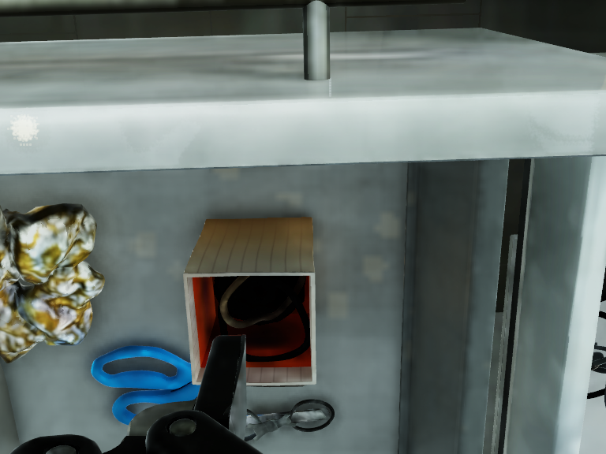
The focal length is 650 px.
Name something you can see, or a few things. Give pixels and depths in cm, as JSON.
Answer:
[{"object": "hair tie", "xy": [307, 344], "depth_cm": 35.5}, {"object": "silver barrette", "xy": [253, 419], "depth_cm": 43.2}]

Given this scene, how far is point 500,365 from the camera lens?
44.2 cm

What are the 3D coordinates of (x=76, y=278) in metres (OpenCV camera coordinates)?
(-0.127, 0.029, 0.366)

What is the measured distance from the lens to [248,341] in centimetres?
37.5

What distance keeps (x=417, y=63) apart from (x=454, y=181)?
0.356ft

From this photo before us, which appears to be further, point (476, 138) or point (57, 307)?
point (57, 307)

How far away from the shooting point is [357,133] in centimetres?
17.6

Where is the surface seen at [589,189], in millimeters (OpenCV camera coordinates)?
(135, -18, 309)

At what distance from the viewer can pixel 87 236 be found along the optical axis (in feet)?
1.187

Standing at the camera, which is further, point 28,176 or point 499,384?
point 499,384

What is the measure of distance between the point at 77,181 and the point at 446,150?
26.2cm

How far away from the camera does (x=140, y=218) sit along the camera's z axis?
387 millimetres

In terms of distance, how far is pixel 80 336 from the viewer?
0.383 meters

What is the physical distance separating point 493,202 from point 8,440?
1.112ft

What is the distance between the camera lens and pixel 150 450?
103 millimetres

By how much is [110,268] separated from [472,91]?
0.281 m

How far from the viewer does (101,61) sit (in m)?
0.272

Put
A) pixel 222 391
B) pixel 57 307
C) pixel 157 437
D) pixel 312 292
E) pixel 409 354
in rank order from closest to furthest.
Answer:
pixel 157 437 → pixel 222 391 → pixel 312 292 → pixel 57 307 → pixel 409 354
